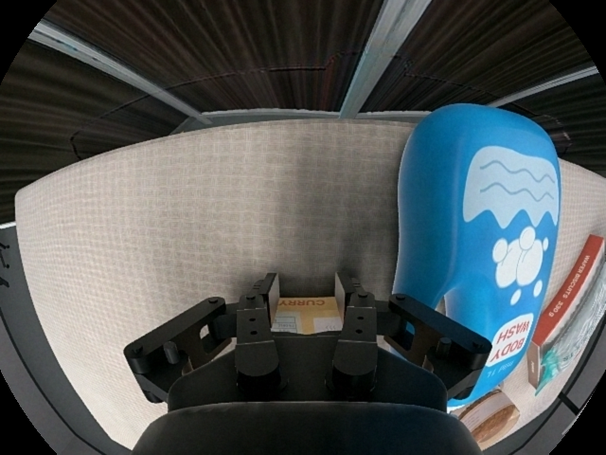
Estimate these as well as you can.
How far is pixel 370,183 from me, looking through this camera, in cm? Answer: 14.6 cm
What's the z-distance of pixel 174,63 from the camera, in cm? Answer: 35.0 cm
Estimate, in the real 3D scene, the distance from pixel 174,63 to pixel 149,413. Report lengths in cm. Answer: 63.8 cm
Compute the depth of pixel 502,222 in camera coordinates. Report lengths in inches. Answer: 3.5 in
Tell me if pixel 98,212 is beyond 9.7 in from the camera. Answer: no
